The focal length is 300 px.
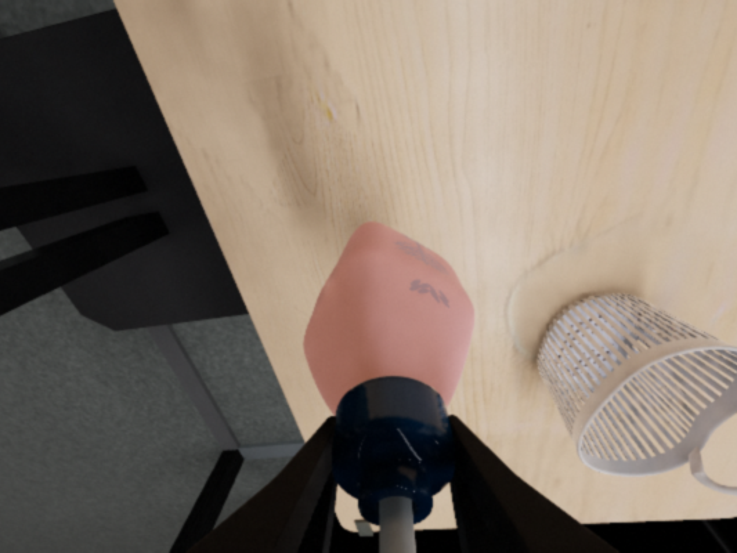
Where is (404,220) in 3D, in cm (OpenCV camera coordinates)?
(3.2, -4.8, 25.9)

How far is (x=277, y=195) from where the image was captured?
0.259 meters

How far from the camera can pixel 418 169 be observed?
0.239m

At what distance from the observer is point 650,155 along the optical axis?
220mm

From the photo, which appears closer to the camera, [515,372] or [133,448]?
[515,372]

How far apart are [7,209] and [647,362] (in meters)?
0.724

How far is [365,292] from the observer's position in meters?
0.112

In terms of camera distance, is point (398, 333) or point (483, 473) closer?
point (483, 473)

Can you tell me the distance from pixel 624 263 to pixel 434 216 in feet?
0.579

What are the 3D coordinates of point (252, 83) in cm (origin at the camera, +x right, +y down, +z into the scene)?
(-8.3, -14.0, 22.4)

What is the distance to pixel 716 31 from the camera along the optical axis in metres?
0.185

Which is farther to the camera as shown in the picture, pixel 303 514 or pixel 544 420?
pixel 544 420

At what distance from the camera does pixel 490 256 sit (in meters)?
0.267

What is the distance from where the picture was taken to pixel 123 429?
4.660ft

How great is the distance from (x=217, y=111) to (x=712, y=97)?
357mm

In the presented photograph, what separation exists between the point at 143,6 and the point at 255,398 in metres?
1.297

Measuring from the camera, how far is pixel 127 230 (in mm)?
595

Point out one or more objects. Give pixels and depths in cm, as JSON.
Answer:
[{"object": "white basket", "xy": [627, 325], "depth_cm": 22.6}, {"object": "pink pump bottle", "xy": [396, 393], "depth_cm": 8.7}]
